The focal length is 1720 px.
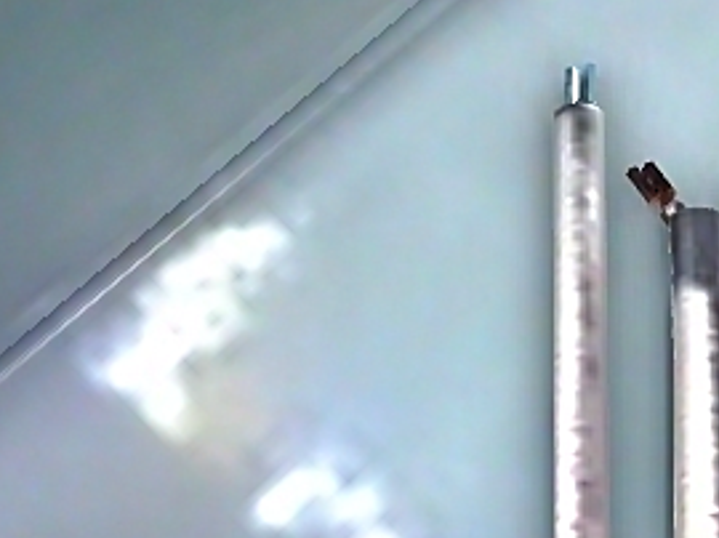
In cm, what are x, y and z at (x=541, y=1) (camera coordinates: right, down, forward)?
(3.0, -4.4, 28.3)

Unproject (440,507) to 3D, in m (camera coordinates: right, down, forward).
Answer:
(0.012, 0.035, 0.252)

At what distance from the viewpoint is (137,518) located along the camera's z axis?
10.11 inches

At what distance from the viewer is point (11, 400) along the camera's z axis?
0.874 ft

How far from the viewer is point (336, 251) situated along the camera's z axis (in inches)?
10.62

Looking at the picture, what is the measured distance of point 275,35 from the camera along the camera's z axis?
26.0 cm

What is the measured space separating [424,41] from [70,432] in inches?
3.31

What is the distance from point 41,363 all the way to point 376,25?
7.5 cm

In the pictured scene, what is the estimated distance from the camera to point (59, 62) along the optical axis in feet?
0.75

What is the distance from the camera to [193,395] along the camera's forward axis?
0.26 metres

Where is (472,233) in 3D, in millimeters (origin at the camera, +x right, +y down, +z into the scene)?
(18, -6, 268)

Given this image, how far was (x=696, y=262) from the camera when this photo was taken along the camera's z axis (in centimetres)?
25.3

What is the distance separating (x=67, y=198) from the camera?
0.822 feet

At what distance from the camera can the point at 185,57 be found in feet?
0.81
